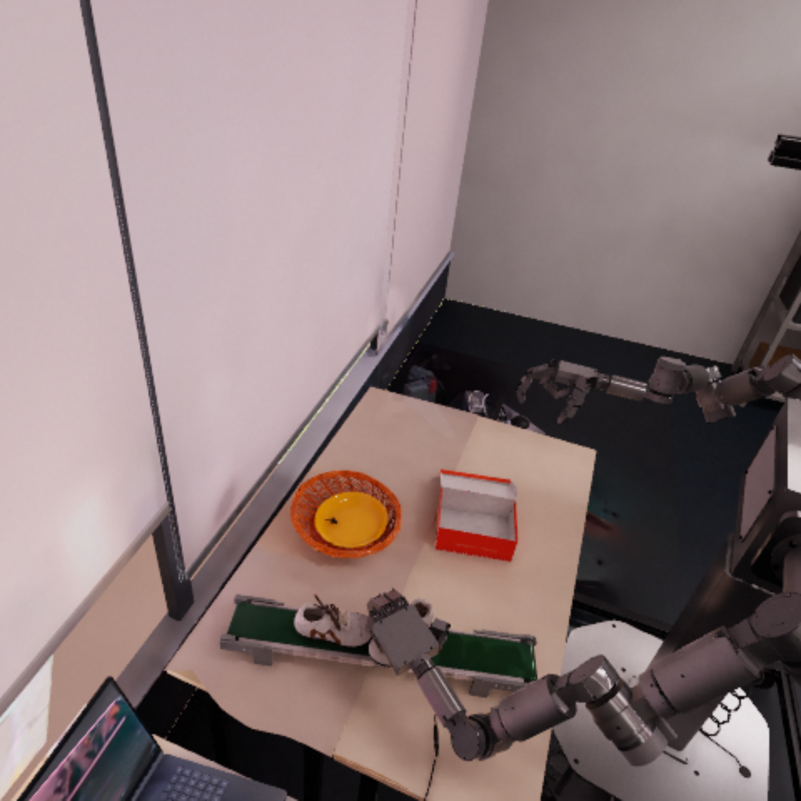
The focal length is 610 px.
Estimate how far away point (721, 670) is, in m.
0.866
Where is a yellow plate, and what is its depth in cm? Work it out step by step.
Location: (357, 514)
Edge pixels: (313, 519), (388, 519)
Span in pixels = 388 - 313 = 75 px
Actual span: about 20.4 cm
Distance = focal length * actual span / span in pixels = 610 * 20.4 / 75 = 165.9 cm
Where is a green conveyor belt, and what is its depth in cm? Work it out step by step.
Location: (257, 626)
Edge pixels: (230, 620), (367, 665)
Span in pixels = sqrt((367 - 230)^2 + (665 - 620)^2) = 144 px
Actual span: about 31.5 cm
Distance = focal length * actual span / span in pixels = 610 * 31.5 / 144 = 133.4 cm
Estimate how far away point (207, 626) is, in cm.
140.7
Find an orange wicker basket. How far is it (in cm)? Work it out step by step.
Location: (307, 536)
Edge pixels: (290, 513), (402, 513)
Span in pixels = 402 - 290 = 112 px
Actual span: about 29.7 cm
Distance = focal length * actual span / span in pixels = 610 * 29.7 / 112 = 161.8 cm
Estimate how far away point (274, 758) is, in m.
1.865
